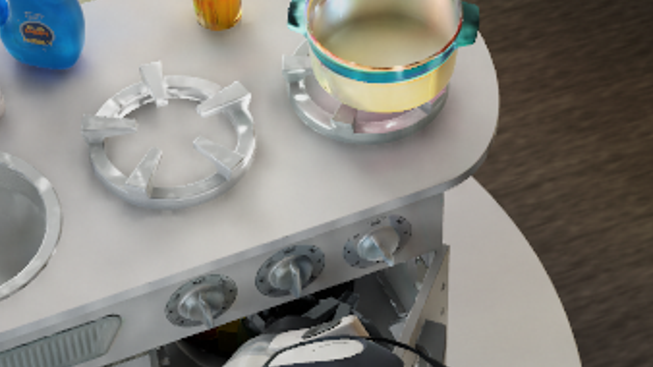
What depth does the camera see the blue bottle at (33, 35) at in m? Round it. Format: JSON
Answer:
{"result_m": 1.7}
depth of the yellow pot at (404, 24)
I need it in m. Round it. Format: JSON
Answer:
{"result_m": 1.7}
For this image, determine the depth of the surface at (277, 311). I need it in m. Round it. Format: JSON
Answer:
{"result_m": 1.8}
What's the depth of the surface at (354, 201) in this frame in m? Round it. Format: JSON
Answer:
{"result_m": 1.7}
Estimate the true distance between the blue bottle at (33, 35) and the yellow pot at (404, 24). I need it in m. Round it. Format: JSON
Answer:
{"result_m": 0.3}
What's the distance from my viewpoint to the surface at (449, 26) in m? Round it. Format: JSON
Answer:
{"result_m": 1.7}
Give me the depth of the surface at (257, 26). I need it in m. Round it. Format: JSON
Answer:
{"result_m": 1.8}
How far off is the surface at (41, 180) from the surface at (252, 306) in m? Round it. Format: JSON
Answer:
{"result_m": 0.2}
